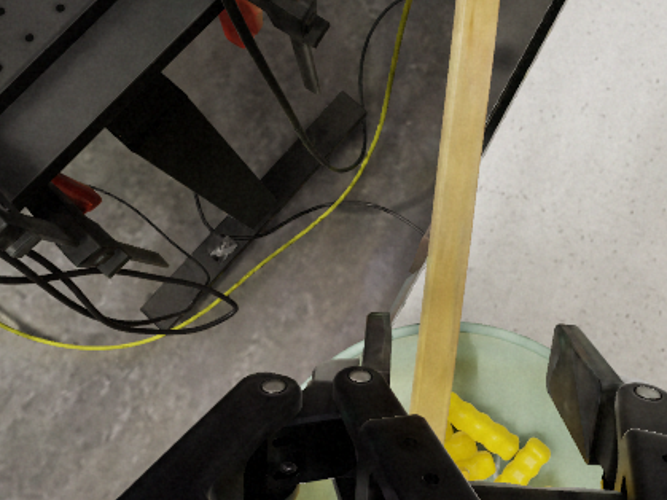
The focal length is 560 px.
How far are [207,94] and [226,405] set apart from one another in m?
1.226

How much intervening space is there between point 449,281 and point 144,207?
3.693ft

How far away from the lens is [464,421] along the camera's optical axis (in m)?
0.278

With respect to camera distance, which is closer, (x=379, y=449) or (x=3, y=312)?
(x=379, y=449)

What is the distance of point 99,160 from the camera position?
1248 mm

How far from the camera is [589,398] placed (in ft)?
0.430

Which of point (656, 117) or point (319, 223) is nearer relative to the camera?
point (656, 117)

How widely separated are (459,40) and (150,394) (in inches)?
45.65

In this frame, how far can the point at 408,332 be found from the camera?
22.7 cm

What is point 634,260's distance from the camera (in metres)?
0.309

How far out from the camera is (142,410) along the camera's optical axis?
1186mm

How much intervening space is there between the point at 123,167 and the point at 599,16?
3.640ft

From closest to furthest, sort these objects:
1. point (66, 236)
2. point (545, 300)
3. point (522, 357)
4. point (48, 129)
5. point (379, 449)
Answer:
point (379, 449)
point (522, 357)
point (545, 300)
point (48, 129)
point (66, 236)

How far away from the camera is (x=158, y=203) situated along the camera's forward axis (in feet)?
4.033

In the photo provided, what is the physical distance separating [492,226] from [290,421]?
23.1cm

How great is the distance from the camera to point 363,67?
4.037 feet

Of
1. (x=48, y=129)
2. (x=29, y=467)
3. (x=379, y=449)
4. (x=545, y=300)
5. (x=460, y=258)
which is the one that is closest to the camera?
(x=379, y=449)

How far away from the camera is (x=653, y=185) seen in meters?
0.313

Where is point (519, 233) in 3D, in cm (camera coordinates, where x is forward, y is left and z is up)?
(31.5, -10.8, 1.0)

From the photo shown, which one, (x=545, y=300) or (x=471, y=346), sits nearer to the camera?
(x=471, y=346)

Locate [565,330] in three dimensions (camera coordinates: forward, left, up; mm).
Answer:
(154, -65, -22)

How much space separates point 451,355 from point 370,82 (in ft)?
3.575

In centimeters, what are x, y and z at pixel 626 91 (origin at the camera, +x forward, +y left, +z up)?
(31.9, -17.5, 9.5)
